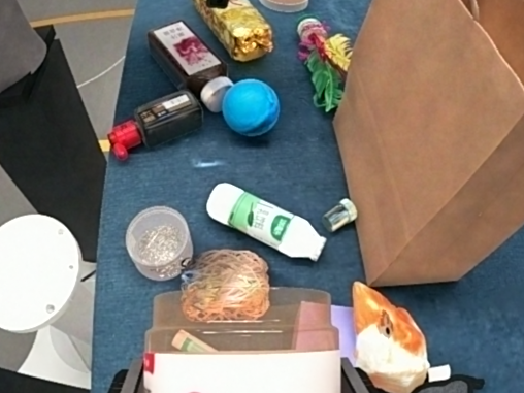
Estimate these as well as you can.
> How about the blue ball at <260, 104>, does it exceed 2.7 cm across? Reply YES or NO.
YES.
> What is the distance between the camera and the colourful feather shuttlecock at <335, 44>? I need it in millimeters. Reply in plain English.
The colourful feather shuttlecock at <335, 44> has a depth from the camera of 459 mm.
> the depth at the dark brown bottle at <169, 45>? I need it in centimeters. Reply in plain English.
The distance between the lens and the dark brown bottle at <169, 45> is 46.2 cm.
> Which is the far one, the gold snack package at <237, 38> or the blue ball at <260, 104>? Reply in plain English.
Of the gold snack package at <237, 38> and the blue ball at <260, 104>, the one with the larger depth is the gold snack package.
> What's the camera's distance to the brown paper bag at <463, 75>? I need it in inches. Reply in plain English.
The brown paper bag at <463, 75> lies at roughly 7.4 in from the camera.
